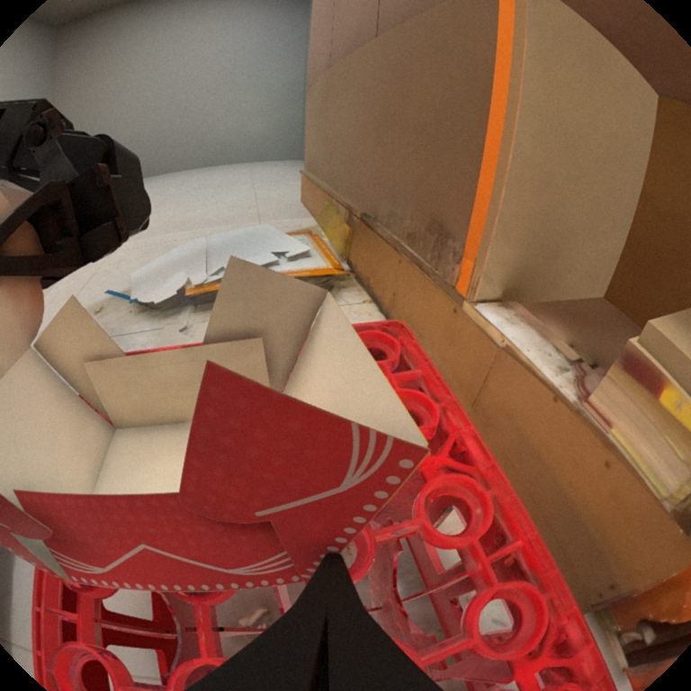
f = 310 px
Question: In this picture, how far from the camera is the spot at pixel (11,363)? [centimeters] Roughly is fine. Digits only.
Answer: 10

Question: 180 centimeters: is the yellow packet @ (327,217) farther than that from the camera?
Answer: No.

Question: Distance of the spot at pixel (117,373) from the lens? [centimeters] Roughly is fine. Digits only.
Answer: 14

